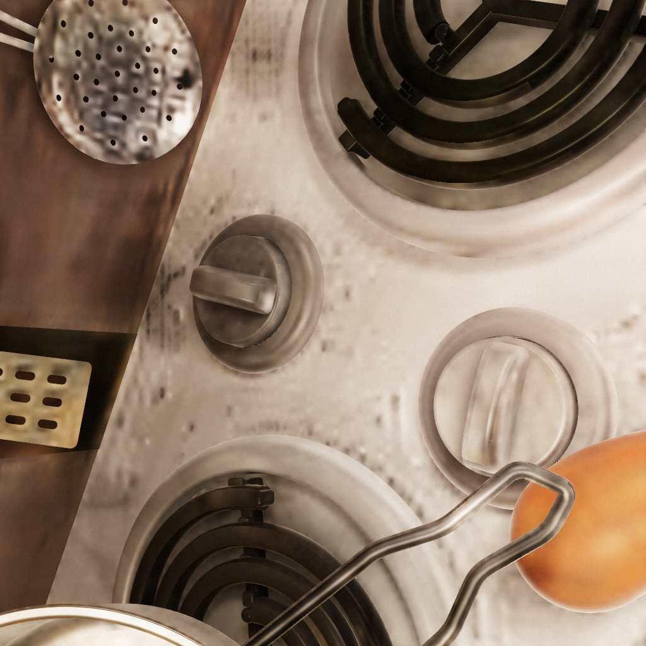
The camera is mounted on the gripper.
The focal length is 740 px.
Question: Depth-wise, the silver metal pot at (266,634) or the stove knob at (255,289): which comes first?
Answer: the silver metal pot

Question: Tell me how far it is between the slotted spatula at (43,367) and the hanging metal skimmer at (93,17).
Answer: 106 mm

Question: Next: the slotted spatula at (43,367) or the spot at (467,595), which is closer to the camera?
Answer: the spot at (467,595)

Question: Need depth of the hanging metal skimmer at (93,17) from the camera.
Answer: 213 mm

Question: The spot at (614,458) is how far from the camera?
Answer: 160 mm

Question: Which is the more faraway one, the spot at (161,530) or the spot at (480,91)?
Answer: the spot at (161,530)

Question: What is the direct line distance between the stove knob at (255,289) and the spot at (161,530)?
Answer: 85 mm

